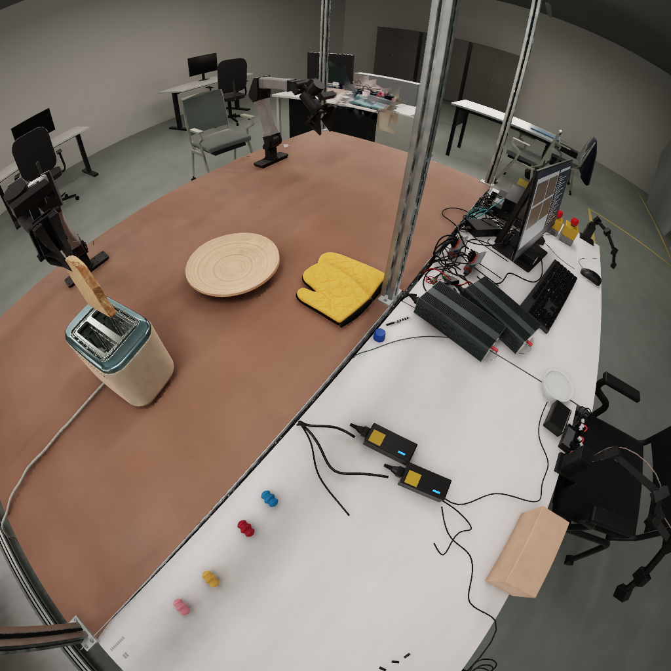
range to the toaster cord at pixel column 57, row 434 - 0.603 m
lens-to-monitor at pixel column 546, row 185 distance - 0.825 m
estimated depth of the spot at column 294, row 167 - 1.484 m
the round beige plate at pixel column 215, row 263 depth - 0.984 m
estimated depth of the spot at column 305, row 315 - 0.886 m
estimated 3D distance, the keyboard at pixel column 552, row 301 to the round beige plate at pixel column 215, row 263 - 1.155 m
distant one of the keyboard at pixel column 552, row 301, the bread slice at pixel column 97, row 295 - The keyboard
